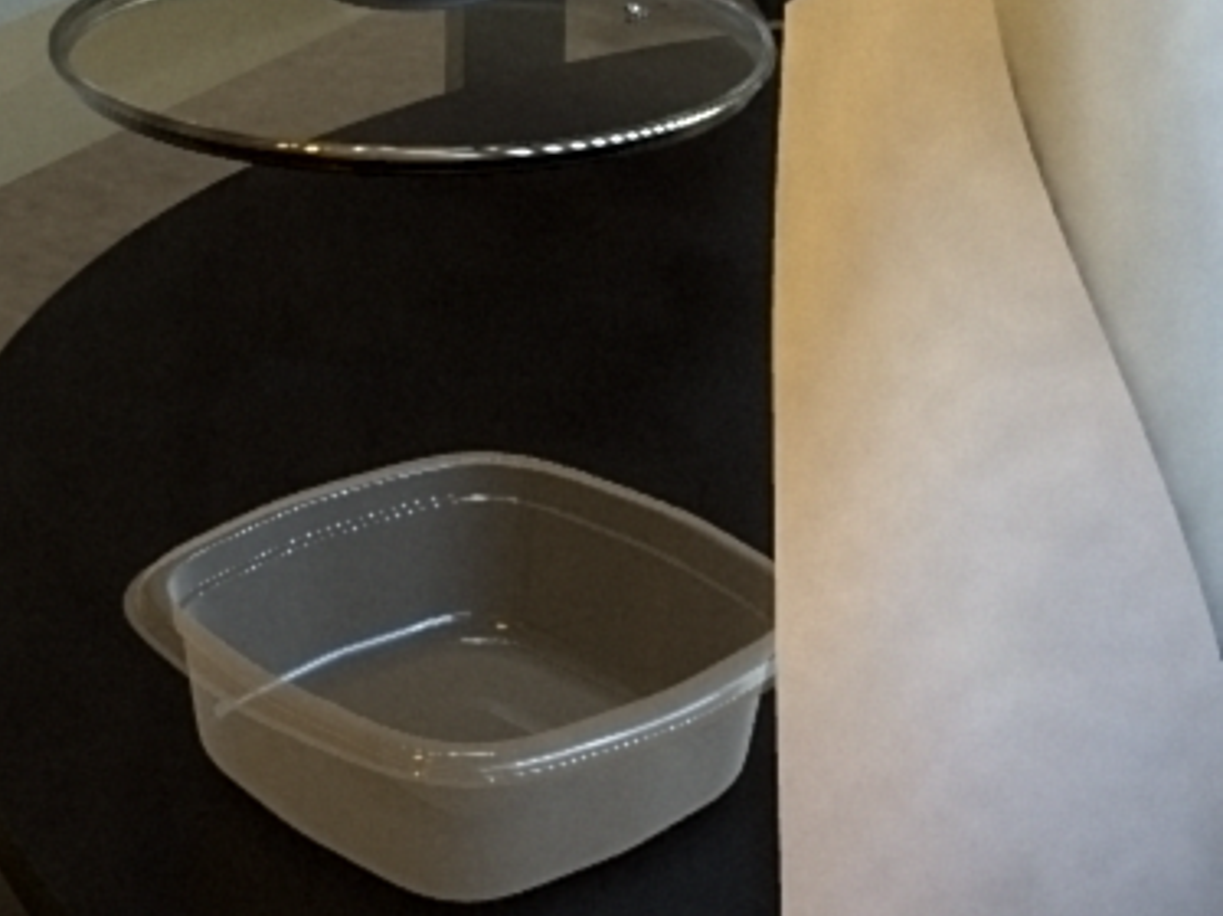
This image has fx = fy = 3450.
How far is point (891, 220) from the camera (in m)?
0.847
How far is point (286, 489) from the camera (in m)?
1.190
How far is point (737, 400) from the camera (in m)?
1.255
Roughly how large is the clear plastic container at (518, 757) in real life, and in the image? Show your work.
Physical size ≈ 17.1 cm
Opposite edges: (219, 765), (762, 556)
Size in the image = √((762 − 219)² + (765 − 556)²) = 582 px
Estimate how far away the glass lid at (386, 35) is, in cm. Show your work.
Physical size ≈ 26.8 cm
Opposite edges: (49, 35), (770, 35)
Size in the image = 770 − 49 = 721 px
Distance from the camera = focal length × physical size / size in the image = 3450 × 26.8 / 721 = 128.2 cm
